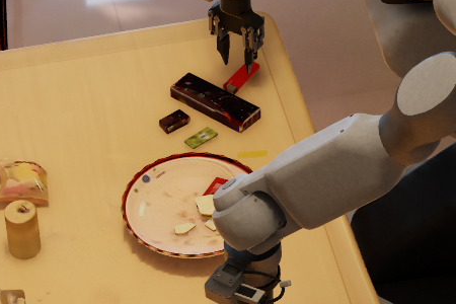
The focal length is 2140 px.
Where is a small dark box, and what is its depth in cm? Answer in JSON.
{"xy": [171, 123], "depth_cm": 350.2}
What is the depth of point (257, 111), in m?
3.503
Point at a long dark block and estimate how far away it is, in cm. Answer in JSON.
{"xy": [204, 100], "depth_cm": 352.6}
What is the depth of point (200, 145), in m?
3.475
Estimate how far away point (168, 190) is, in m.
3.380
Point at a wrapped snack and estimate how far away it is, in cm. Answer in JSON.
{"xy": [25, 180], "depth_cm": 338.1}
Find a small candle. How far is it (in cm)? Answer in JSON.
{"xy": [18, 224], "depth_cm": 325.7}
